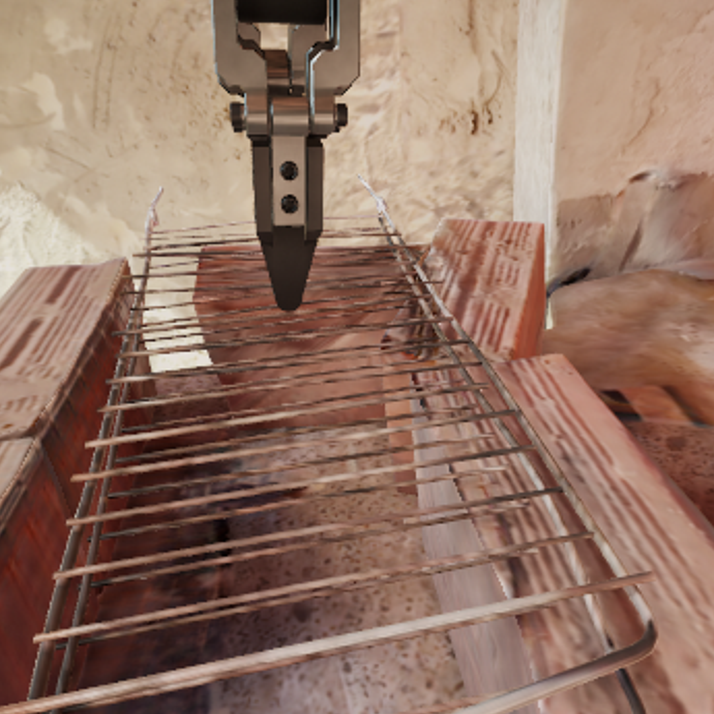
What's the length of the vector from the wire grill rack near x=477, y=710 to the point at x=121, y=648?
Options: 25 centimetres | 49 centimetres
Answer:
25 centimetres
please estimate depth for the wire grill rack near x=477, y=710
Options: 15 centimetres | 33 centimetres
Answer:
15 centimetres
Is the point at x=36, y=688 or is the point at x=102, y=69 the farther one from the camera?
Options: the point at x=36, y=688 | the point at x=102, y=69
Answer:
the point at x=102, y=69
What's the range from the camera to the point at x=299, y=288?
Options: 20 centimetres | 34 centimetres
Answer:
20 centimetres
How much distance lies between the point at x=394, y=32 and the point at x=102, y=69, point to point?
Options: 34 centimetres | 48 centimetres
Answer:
48 centimetres
